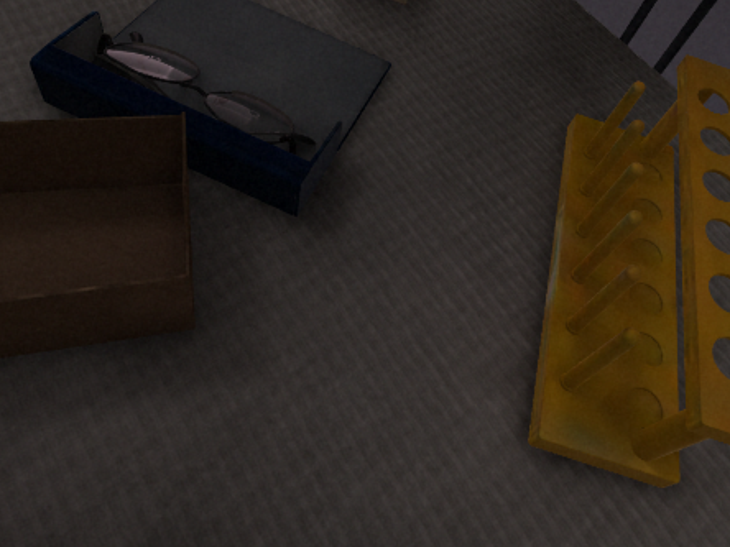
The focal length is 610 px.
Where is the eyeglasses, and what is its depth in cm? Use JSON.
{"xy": [137, 53], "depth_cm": 35.1}
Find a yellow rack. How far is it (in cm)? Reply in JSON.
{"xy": [623, 395], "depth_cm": 30.3}
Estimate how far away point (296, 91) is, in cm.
38.2
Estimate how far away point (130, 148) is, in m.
0.30
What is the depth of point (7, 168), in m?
0.29
